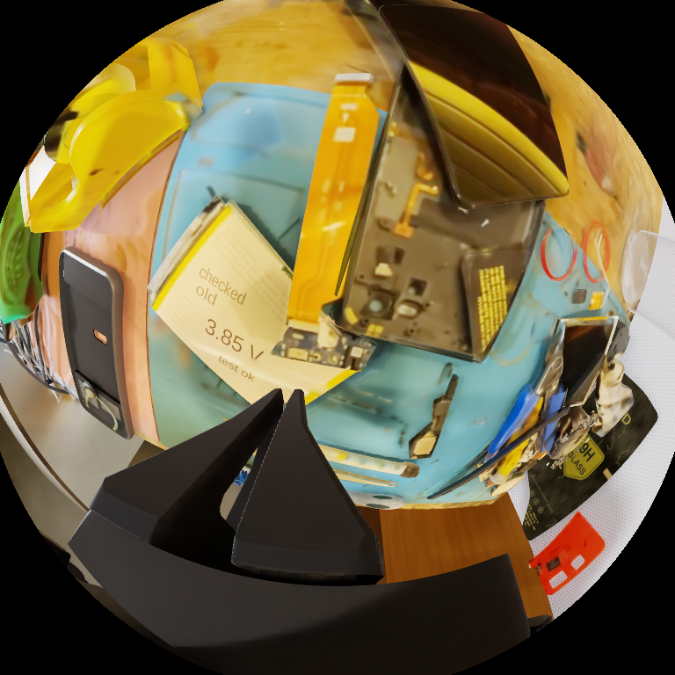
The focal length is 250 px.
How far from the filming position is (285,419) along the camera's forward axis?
65 millimetres

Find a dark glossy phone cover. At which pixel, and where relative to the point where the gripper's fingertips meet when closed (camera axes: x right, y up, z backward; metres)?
[475, 97], offset (0.074, 0.120, 0.049)

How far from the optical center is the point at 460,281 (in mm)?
92

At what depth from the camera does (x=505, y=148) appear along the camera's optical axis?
0.060m

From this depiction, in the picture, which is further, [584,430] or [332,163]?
[584,430]

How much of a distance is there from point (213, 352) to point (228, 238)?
0.054 meters

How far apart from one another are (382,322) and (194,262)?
0.083 meters

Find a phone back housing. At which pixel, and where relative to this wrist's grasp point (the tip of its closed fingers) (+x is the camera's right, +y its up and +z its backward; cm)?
(407, 291), offset (4.8, 4.5, 0.5)

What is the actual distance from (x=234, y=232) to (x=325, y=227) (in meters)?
0.035

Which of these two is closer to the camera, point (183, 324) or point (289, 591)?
point (289, 591)

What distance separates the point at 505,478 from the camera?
143 mm

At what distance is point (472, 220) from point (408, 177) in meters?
0.031

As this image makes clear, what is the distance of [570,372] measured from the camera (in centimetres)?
11.0

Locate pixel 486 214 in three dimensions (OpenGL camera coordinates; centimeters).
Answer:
(6.1, 5.0, -7.8)

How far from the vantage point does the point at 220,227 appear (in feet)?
0.267

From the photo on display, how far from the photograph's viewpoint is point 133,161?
0.063 meters

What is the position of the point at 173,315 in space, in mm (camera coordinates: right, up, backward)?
(-77, 11, -98)

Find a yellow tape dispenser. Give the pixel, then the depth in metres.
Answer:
(162, 123), 0.052 metres

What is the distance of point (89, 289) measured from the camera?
0.292ft

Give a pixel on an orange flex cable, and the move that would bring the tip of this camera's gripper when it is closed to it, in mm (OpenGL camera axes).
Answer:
(339,133), offset (21, 101, 31)

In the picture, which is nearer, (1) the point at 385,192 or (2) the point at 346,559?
(2) the point at 346,559
